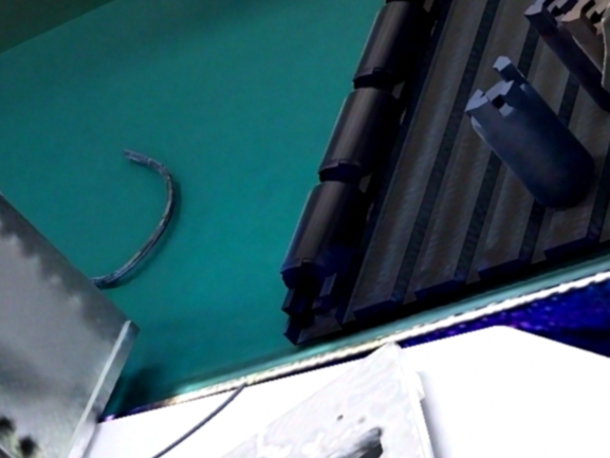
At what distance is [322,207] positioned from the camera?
0.987 m

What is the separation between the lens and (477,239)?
932 millimetres

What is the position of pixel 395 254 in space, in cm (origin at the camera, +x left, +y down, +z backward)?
(-4.0, 1.1, -95.9)

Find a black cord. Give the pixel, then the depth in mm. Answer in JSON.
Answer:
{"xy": [153, 241], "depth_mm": 1136}

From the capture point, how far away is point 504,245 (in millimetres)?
907

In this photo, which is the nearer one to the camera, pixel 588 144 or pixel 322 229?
pixel 588 144

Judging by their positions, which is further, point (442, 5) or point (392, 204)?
point (442, 5)

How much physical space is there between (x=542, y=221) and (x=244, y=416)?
15.4cm

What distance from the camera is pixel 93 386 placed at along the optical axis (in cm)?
101.3

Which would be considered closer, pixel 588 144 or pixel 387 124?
pixel 588 144

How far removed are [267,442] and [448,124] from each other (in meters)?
0.207

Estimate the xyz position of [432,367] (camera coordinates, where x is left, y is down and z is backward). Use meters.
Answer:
(-0.051, 0.056, -0.868)

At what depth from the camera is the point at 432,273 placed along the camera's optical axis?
92.9 centimetres

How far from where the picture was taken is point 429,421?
845 millimetres

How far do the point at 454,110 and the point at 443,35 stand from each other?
7.7 cm

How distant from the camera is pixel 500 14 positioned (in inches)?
41.51

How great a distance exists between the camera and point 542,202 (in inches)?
35.45
